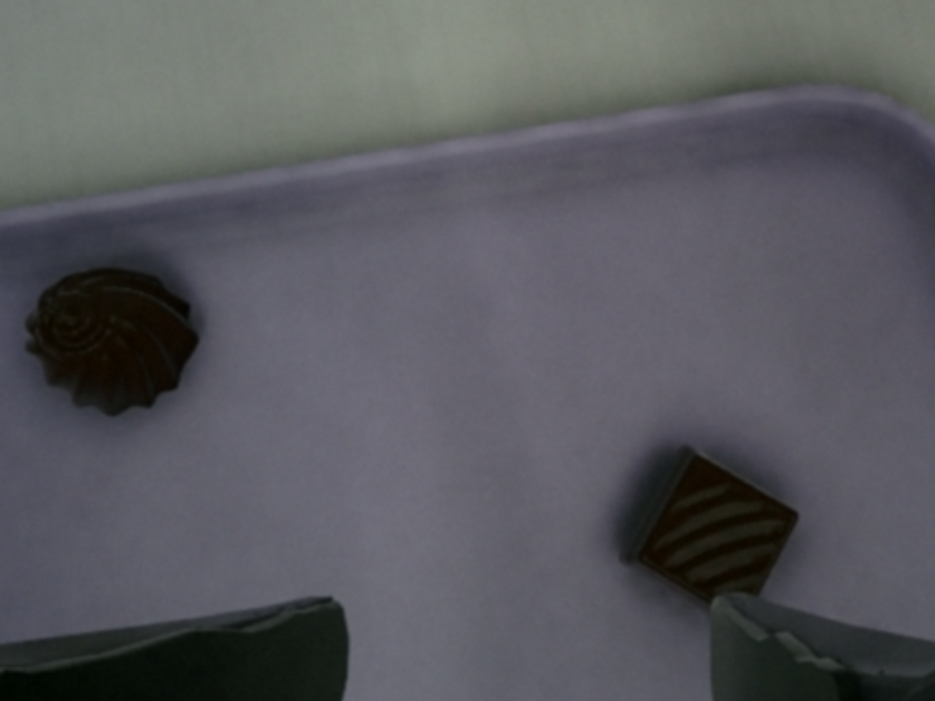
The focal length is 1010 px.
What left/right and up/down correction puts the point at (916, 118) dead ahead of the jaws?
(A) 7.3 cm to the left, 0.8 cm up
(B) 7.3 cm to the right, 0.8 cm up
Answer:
B
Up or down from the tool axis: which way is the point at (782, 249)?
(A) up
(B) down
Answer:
B
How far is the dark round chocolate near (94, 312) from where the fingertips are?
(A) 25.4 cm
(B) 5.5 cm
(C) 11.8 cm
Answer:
C
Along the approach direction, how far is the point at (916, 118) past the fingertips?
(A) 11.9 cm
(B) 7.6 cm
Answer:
A
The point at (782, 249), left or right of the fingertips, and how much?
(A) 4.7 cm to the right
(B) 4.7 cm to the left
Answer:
A
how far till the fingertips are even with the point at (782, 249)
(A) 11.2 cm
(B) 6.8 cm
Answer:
A
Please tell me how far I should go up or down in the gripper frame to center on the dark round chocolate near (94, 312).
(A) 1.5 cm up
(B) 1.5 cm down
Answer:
B
